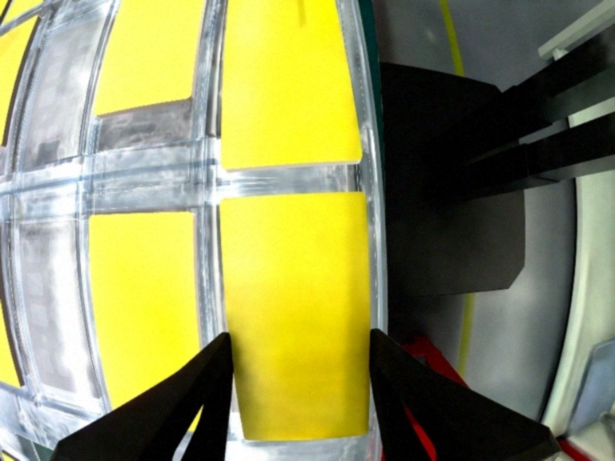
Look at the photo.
The spot at pixel (395, 253) vs the spot at pixel (138, 248), which is nearer the lens?
Between the spot at pixel (395, 253) and the spot at pixel (138, 248), the one closer to the camera is the spot at pixel (138, 248).
The spot at pixel (302, 94) vs the spot at pixel (221, 394), which is nearer the lens?
Between the spot at pixel (302, 94) and the spot at pixel (221, 394), the one closer to the camera is the spot at pixel (221, 394).
The spot at pixel (331, 341) vs the spot at pixel (205, 394), which is nearer the lens?
Between the spot at pixel (331, 341) and the spot at pixel (205, 394), the one closer to the camera is the spot at pixel (205, 394).
How far from the camera would you say the spot at pixel (250, 5) is?
The spot at pixel (250, 5) sits 4.6 inches from the camera.
Estimate the distance that separates the spot at pixel (221, 394) and the spot at pixel (302, 94).
The spot at pixel (221, 394) and the spot at pixel (302, 94) are 4.6 inches apart.
what's the real distance the spot at pixel (395, 253) to the spot at pixel (250, 5)
The distance of the spot at pixel (395, 253) from the spot at pixel (250, 5) is about 24.8 inches.
